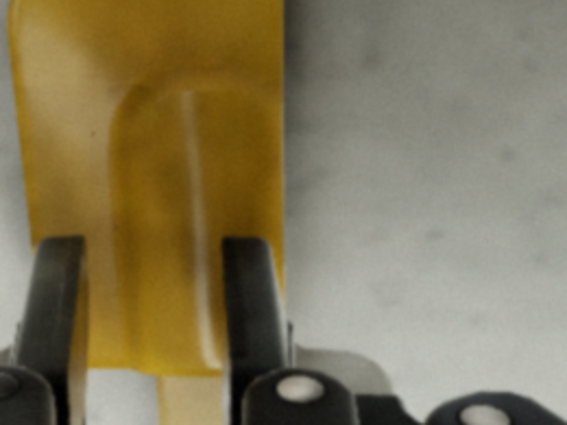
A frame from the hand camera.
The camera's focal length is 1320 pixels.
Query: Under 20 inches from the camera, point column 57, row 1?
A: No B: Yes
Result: B
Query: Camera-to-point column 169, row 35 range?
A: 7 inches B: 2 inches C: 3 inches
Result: A
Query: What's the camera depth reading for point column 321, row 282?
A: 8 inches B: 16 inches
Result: A
